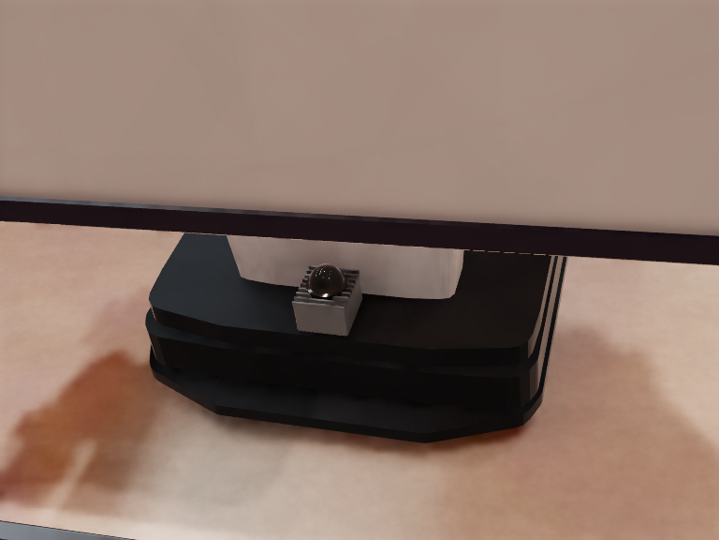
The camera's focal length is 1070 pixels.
> what is distance of the spot at (714, 454) to the camera
A. 6.6 feet
B. 16.9 feet
C. 10.6 feet
D. 4.2 feet
D. 4.2 feet
> what is distance of the spot at (131, 22) to the camera
A. 0.9 feet
B. 3.3 feet
C. 1.7 feet
D. 0.5 feet
C. 1.7 feet
> what is distance of the spot at (680, 373) to the camera
A. 8.9 feet
B. 4.5 feet
B. 4.5 feet
> what is distance of the spot at (254, 431) to the camera
A. 2.2 feet
B. 4.5 feet
C. 9.1 feet
B. 4.5 feet
> what is distance of the spot at (344, 405) to the camera
A. 4.4 feet
B. 2.6 feet
C. 1.5 feet
A. 4.4 feet
